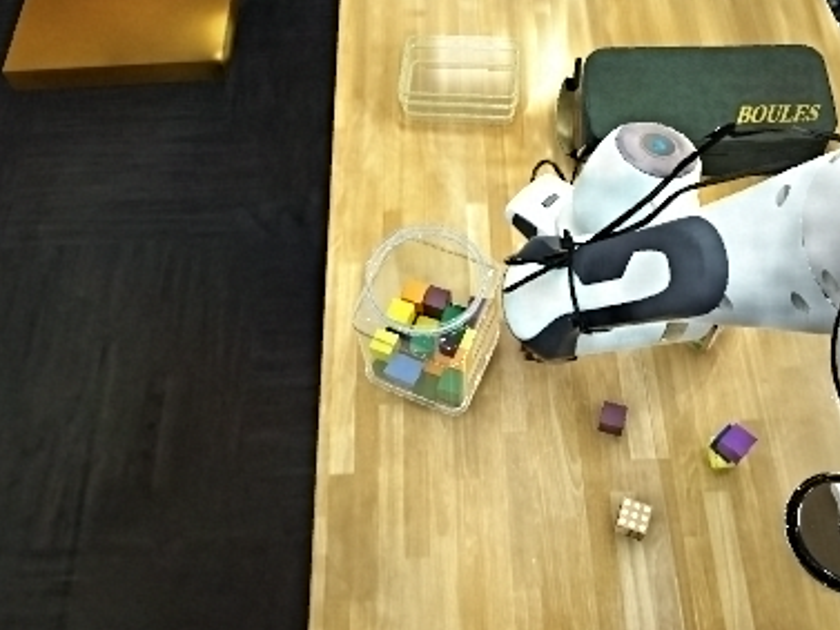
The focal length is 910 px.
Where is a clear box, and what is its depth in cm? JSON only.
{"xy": [489, 83], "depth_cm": 117.3}
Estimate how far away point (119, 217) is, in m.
2.082
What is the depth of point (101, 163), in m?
2.169
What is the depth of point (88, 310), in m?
1.956
